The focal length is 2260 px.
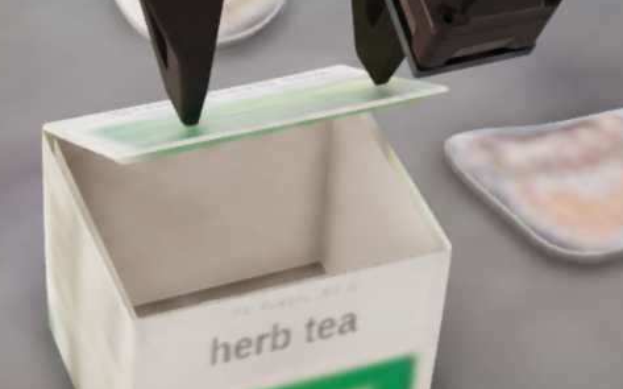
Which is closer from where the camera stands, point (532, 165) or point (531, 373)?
point (531, 373)

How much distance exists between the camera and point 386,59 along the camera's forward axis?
0.547 metres

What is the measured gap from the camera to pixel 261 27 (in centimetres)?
73.6

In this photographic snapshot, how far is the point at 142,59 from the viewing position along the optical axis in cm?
72.6

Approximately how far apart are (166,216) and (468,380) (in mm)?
95

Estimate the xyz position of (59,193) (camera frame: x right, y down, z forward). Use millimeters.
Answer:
(-65, 0, 581)

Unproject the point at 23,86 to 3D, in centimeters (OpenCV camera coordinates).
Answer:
(-9.1, -3.4, 71.3)

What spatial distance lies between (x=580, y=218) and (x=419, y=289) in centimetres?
12.1

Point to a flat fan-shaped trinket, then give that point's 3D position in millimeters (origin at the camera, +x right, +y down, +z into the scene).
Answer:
(589, 179), at (85, -4, 688)

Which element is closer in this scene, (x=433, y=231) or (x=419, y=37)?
(x=419, y=37)

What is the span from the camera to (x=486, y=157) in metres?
0.693

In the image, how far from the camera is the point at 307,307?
55.6 centimetres

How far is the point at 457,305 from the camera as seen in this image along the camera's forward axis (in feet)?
2.135

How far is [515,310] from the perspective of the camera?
2.134 feet

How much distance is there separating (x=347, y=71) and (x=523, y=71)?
0.147 meters

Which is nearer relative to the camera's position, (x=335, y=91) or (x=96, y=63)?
(x=335, y=91)

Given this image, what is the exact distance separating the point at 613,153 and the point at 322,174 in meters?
0.110

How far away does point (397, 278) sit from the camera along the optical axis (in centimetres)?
56.2
